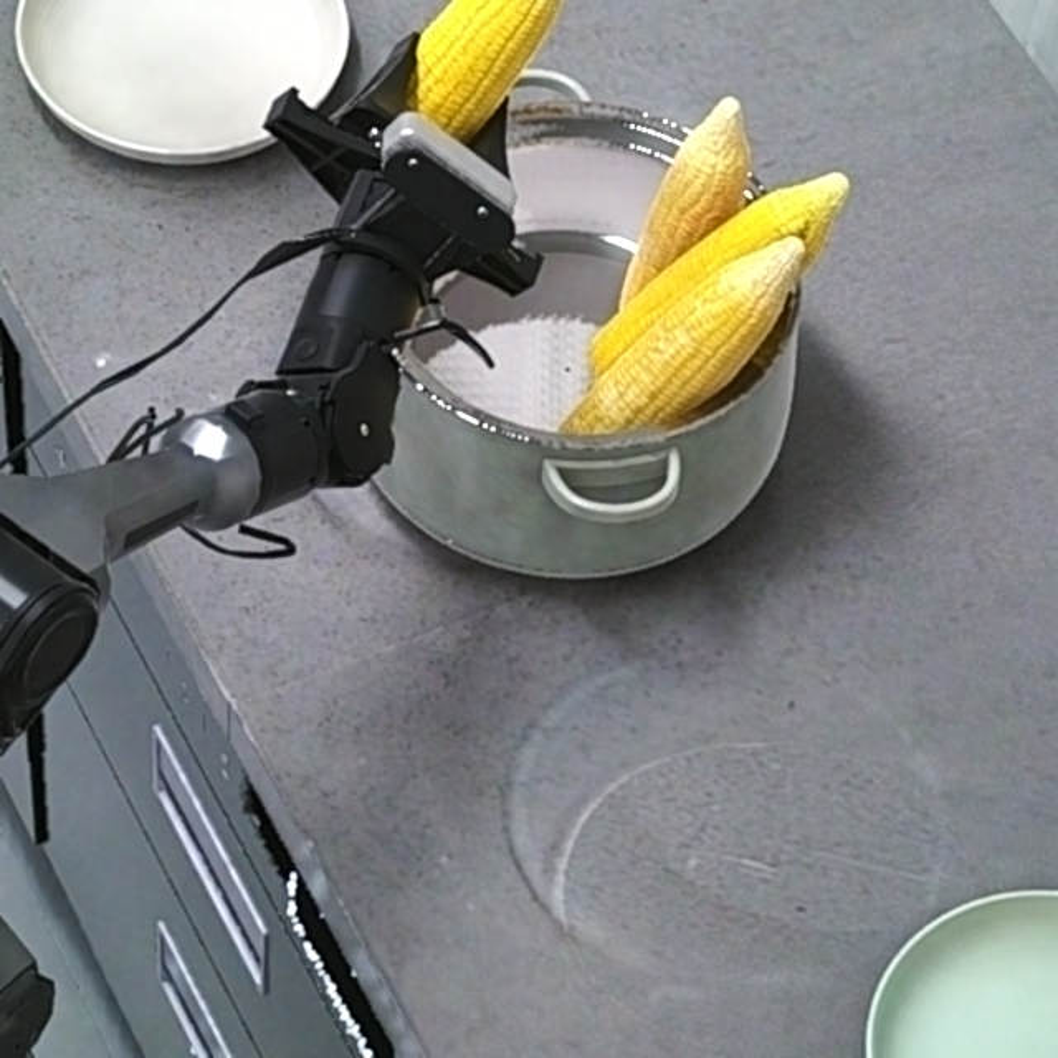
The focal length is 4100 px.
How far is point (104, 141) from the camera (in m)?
2.40
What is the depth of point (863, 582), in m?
2.28
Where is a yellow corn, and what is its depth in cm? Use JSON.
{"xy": [668, 379], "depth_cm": 218.2}
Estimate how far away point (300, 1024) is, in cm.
241.3
